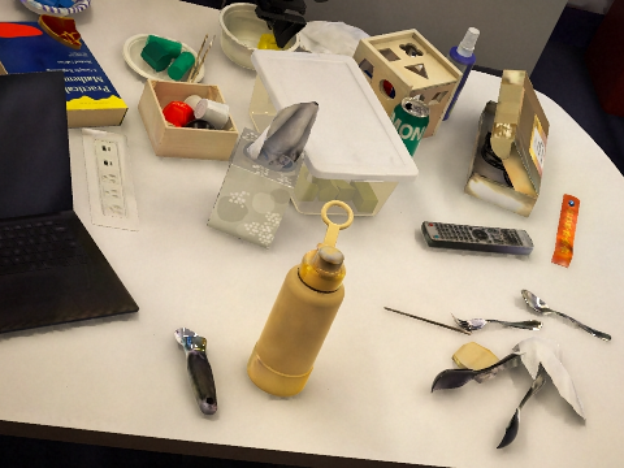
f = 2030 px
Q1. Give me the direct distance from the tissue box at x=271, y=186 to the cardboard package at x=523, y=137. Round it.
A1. 0.6 m

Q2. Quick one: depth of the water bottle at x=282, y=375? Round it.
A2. 3.0 m

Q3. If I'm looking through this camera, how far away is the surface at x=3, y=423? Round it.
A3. 2.8 m

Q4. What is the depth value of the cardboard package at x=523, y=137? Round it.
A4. 3.6 m

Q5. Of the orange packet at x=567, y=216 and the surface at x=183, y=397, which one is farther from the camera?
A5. The orange packet at x=567, y=216

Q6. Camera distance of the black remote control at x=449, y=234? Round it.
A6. 3.4 m

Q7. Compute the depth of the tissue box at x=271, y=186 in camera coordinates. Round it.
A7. 3.2 m

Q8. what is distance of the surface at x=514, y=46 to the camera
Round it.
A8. 5.2 m

